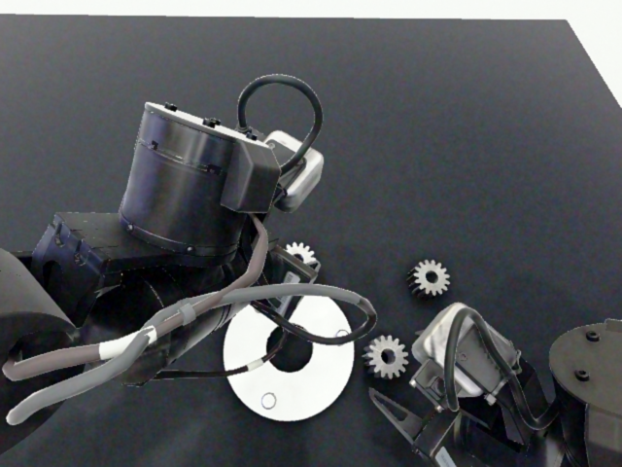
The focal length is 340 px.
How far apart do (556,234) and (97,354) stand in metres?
0.525

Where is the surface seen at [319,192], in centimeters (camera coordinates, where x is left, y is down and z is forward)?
(-1.1, -5.4, 44.6)

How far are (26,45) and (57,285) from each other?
574mm

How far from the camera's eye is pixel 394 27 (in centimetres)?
59.4

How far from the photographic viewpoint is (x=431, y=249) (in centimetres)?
42.7

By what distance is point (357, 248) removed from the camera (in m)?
0.418

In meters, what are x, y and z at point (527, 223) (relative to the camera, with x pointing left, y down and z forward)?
(-0.290, -0.014, 0.454)

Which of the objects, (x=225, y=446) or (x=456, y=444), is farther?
(x=225, y=446)

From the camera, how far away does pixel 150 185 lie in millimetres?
139

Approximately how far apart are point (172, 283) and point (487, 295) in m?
0.378

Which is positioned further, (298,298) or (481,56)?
(481,56)

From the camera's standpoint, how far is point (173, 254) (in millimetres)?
144

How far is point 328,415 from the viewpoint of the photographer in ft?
1.121

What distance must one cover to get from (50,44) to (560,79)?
2.689ft

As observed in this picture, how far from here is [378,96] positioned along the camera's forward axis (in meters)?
0.525

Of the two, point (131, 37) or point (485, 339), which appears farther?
point (131, 37)

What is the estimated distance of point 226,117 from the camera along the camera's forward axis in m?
0.483
